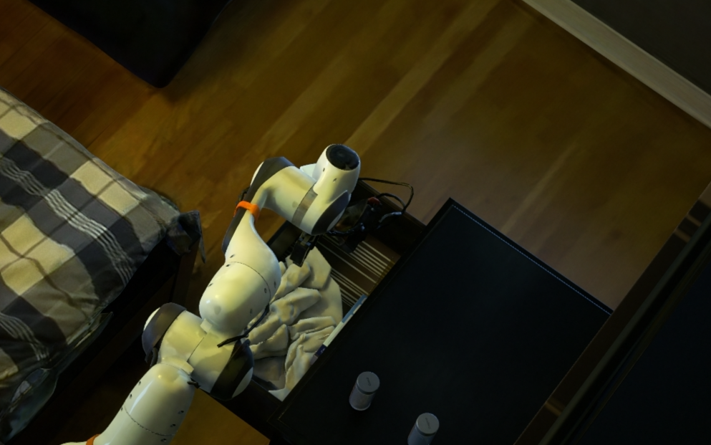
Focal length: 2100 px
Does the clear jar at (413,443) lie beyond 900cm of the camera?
no
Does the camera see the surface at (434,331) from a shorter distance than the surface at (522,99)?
yes
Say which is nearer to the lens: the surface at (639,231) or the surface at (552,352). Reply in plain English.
Going with the surface at (552,352).
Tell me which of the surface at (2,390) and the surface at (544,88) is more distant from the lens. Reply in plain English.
Probably the surface at (544,88).
